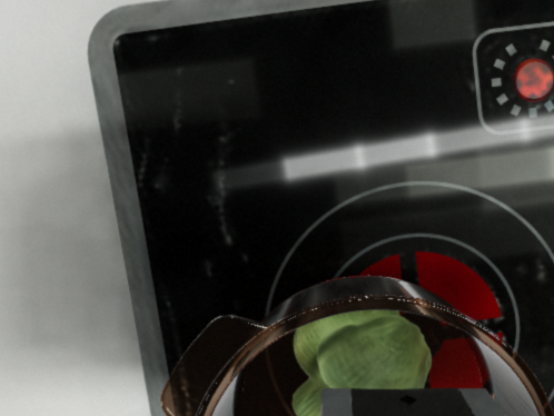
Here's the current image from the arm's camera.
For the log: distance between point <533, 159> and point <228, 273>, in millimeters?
My estimate is 93 mm.

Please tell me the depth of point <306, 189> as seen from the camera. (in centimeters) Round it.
I'd say 16 cm.

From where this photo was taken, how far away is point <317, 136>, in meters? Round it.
0.16 m, roughly.

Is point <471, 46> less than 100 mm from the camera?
no

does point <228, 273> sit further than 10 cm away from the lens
yes

